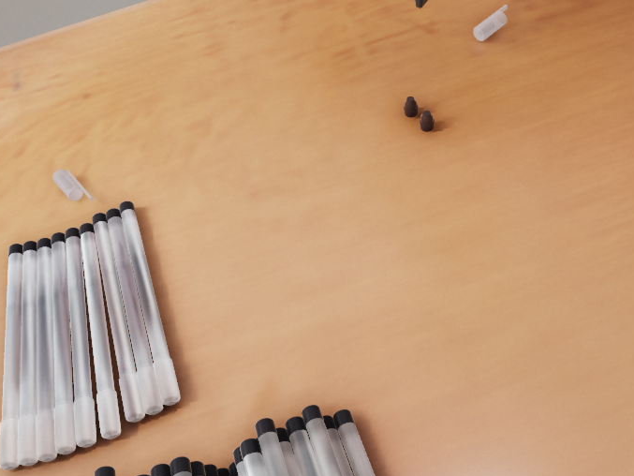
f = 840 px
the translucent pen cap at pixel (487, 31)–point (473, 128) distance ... 9cm
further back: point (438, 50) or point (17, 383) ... point (438, 50)
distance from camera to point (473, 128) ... 53cm
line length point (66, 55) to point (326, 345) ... 34cm
